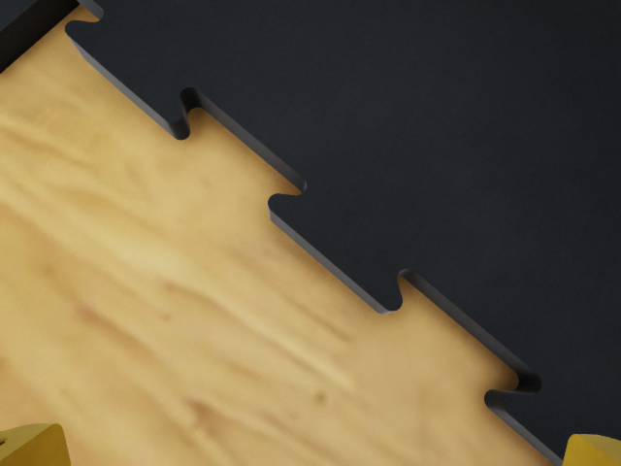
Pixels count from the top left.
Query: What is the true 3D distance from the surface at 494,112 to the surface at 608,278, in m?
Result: about 0.084 meters
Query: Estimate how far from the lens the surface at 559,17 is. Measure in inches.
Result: about 8.5 inches
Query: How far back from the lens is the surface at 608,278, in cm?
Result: about 18.6 centimeters
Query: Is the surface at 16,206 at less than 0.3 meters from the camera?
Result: yes
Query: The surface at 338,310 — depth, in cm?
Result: about 19.9 centimeters
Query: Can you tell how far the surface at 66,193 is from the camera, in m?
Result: about 0.210 meters
